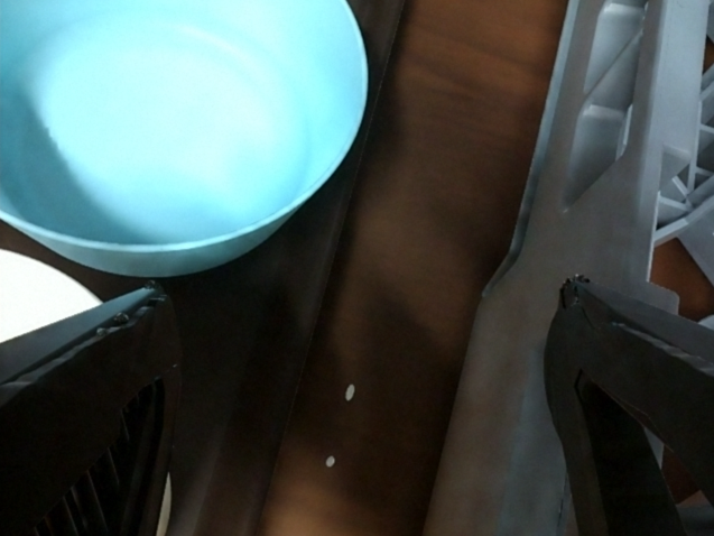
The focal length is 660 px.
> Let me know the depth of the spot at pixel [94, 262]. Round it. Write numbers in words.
Seventeen centimetres
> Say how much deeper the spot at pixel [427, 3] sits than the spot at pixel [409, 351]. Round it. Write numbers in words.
Six centimetres
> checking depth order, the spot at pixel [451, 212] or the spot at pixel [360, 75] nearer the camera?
The spot at pixel [360, 75]
